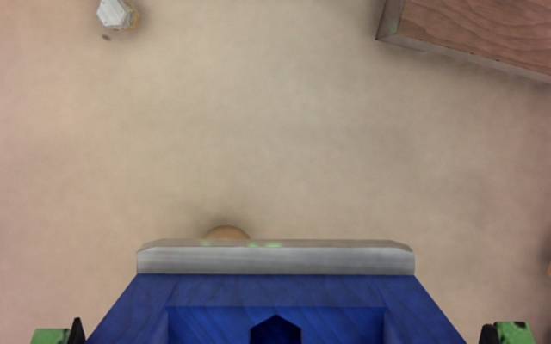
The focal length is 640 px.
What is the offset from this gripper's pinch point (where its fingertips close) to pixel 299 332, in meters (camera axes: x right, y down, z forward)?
(0.005, 0.006, 0.020)

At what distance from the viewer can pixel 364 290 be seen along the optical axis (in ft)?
0.468

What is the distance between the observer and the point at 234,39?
0.900ft

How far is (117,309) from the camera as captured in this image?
0.129m

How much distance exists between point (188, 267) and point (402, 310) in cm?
5.4

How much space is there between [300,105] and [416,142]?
0.054 meters

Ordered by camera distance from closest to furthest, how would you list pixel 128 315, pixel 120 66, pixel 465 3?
pixel 128 315 → pixel 465 3 → pixel 120 66

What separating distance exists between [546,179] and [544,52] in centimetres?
7.7

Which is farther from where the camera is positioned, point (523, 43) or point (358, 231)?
point (358, 231)

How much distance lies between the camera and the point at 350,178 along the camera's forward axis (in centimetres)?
28.4

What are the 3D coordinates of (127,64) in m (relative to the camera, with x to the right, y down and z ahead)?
(-0.064, -0.047, 0.276)

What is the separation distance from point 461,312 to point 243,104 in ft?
0.456

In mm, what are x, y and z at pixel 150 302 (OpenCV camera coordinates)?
(-26, 27, 134)

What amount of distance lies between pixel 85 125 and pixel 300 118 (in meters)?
0.095

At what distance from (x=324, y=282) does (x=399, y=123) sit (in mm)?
147

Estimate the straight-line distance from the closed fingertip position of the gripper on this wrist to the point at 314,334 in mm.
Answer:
11

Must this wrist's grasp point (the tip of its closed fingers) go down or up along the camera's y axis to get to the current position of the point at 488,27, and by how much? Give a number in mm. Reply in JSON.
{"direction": "up", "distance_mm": 82}

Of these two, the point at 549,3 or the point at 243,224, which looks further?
the point at 243,224

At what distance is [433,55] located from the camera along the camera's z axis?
27.6 cm

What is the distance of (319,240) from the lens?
0.527ft

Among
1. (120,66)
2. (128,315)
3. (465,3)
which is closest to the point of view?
(128,315)

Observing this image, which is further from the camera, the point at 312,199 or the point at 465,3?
the point at 312,199

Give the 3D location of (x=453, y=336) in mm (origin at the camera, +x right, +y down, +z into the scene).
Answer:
(32, 30, 116)

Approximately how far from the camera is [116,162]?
11.13 inches

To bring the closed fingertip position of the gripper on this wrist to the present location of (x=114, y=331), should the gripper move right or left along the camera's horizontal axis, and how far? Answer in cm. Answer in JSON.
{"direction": "left", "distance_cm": 3.0}

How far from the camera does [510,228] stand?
0.288 meters

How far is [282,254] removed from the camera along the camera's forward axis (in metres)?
0.154
